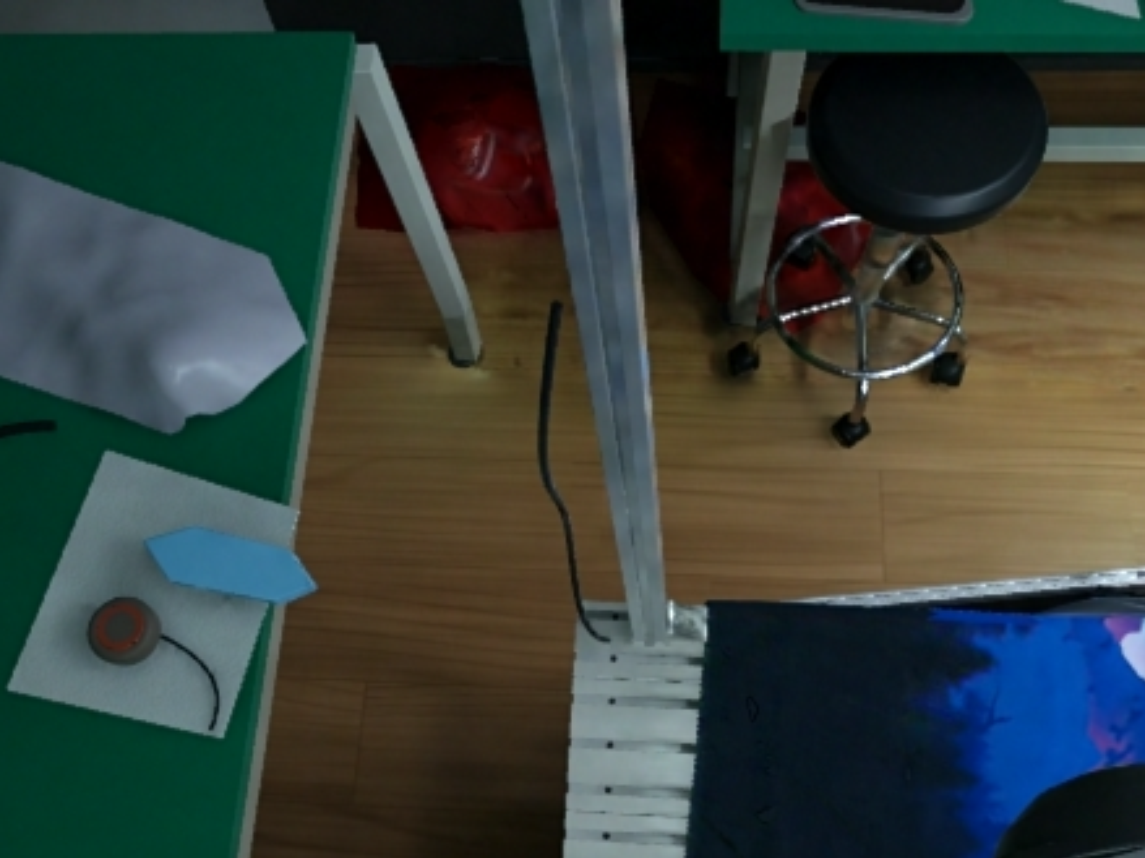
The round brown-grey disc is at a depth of 106.0 cm.
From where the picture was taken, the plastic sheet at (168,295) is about 117.8 cm away.
